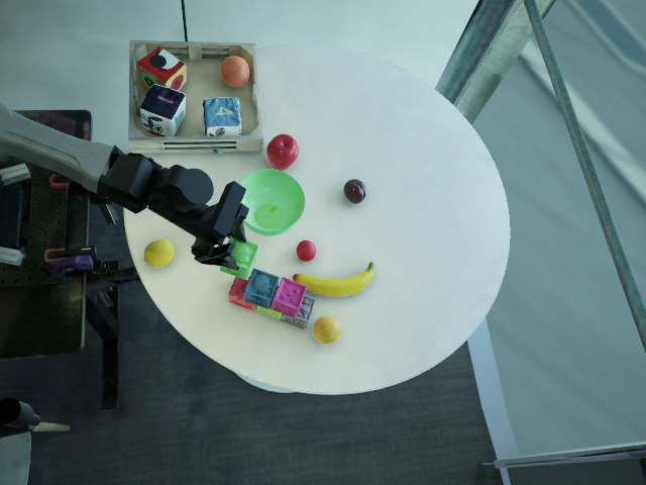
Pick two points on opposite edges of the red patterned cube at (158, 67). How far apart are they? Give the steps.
Physical size ≈ 11.0 cm
Opposite edges: (137, 67), (186, 69)
Size in pixels = √((186 − 137)² + (69 − 67)²) = 49 px
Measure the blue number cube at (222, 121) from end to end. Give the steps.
Physical size ≈ 9.1 cm
Opposite edges: (222, 97), (222, 136)
Size in pixels = 136 − 97 = 39 px
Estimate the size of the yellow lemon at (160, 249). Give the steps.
Physical size ≈ 6.2 cm
Opposite edges: (150, 265), (167, 240)
Size in pixels = √((167 − 150)² + (265 − 240)²) = 30 px
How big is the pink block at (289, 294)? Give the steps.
Physical size ≈ 7.1 cm
Opposite edges: (282, 313), (295, 281)
Size in pixels = √((295 − 282)² + (313 − 281)²) = 35 px
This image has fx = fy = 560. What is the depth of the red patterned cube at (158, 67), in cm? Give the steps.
Depth = focal length × physical size ÷ size in pixels = 560 × 11.0 ÷ 49 = 125.7 cm
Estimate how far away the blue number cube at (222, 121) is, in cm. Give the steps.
Depth = focal length × physical size ÷ size in pixels = 560 × 9.1 ÷ 39 = 130.7 cm
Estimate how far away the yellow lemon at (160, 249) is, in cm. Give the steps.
Depth = focal length × physical size ÷ size in pixels = 560 × 6.2 ÷ 30 = 115.7 cm
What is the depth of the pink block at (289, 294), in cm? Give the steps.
Depth = focal length × physical size ÷ size in pixels = 560 × 7.1 ÷ 35 = 113.6 cm
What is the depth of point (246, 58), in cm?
142.0
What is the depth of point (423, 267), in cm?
129.9
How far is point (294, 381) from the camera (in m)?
1.150
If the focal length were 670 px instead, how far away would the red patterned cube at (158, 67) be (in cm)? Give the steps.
Depth = focal length × physical size ÷ size in pixels = 670 × 11.0 ÷ 49 = 150.4 cm
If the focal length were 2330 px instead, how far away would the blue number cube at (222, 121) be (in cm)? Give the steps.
Depth = focal length × physical size ÷ size in pixels = 2330 × 9.1 ÷ 39 = 543.7 cm
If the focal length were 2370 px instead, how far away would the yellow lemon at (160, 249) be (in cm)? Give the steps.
Depth = focal length × physical size ÷ size in pixels = 2370 × 6.2 ÷ 30 = 489.8 cm
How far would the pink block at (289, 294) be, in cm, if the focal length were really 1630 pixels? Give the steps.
Depth = focal length × physical size ÷ size in pixels = 1630 × 7.1 ÷ 35 = 330.7 cm
